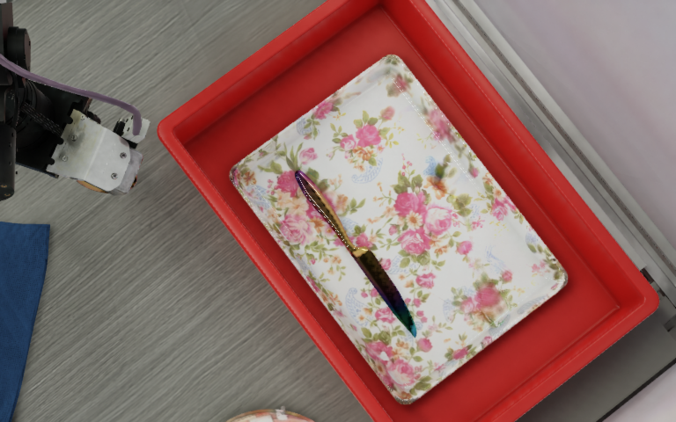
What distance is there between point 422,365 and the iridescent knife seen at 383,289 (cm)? About 8 cm.
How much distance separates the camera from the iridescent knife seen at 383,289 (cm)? Roughly 160 cm from the viewpoint.
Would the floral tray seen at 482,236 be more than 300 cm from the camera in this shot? No
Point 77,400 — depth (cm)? The depth is 157 cm.
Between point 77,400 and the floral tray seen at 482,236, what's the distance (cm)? Around 44 cm.
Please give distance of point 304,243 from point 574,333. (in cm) Just about 29 cm.
